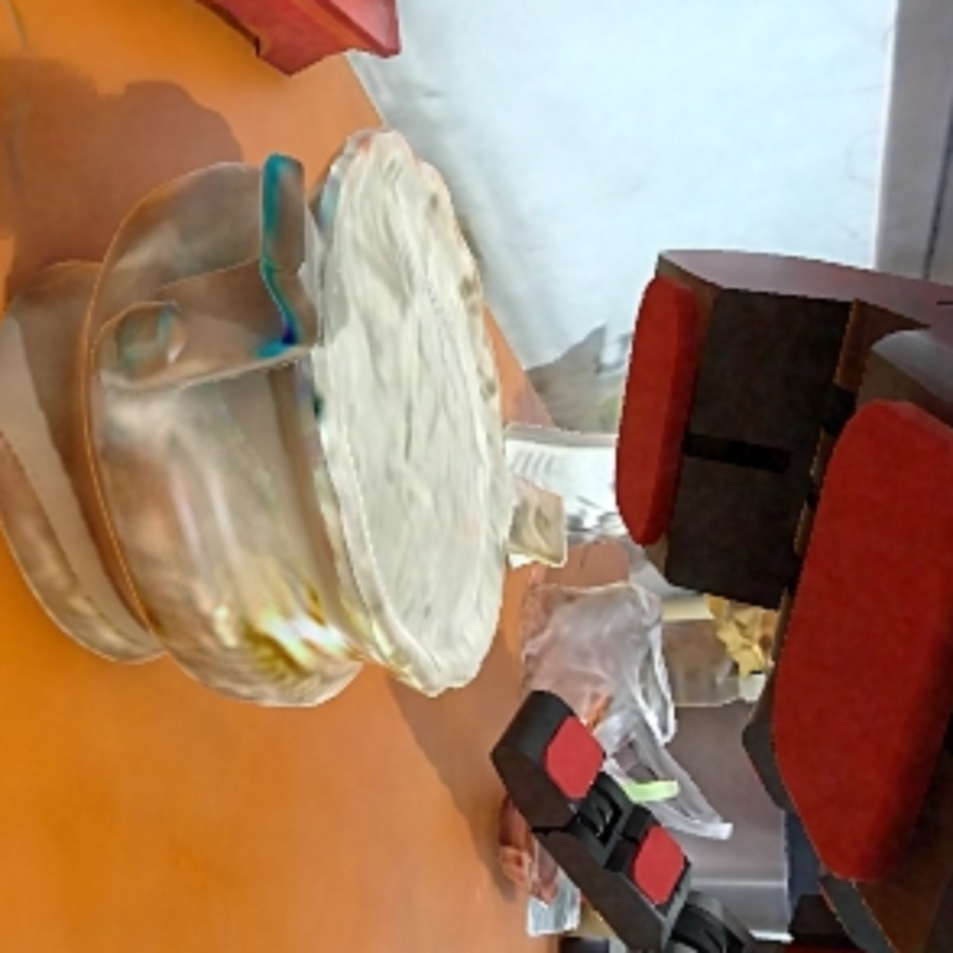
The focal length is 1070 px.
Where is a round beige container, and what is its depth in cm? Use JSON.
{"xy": [312, 400], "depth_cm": 24.5}
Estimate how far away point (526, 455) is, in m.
0.794
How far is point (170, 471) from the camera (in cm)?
26.3
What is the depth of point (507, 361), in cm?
85.8
